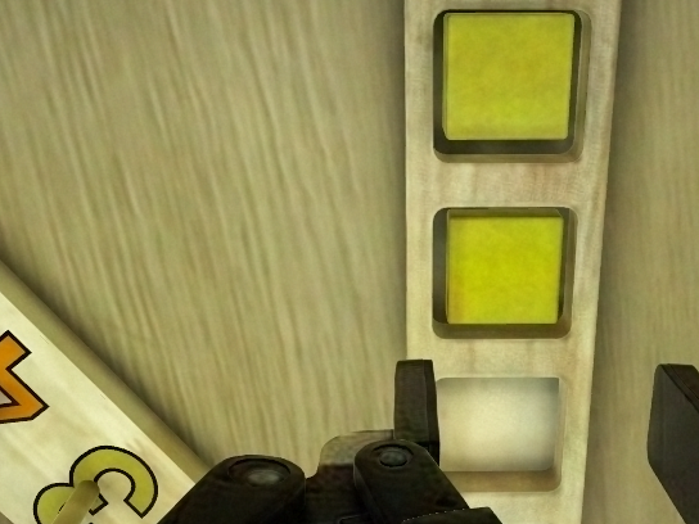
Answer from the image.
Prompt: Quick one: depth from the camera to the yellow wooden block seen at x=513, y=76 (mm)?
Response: Its depth is about 206mm.

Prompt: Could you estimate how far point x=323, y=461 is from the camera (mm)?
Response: The camera is 130mm from point x=323, y=461.

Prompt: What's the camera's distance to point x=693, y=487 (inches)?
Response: Point x=693, y=487 sits about 5.5in away.

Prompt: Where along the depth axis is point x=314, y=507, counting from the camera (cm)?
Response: 11.8cm from the camera.

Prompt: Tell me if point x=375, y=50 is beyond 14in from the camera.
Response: No.

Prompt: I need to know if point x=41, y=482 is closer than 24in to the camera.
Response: Yes.

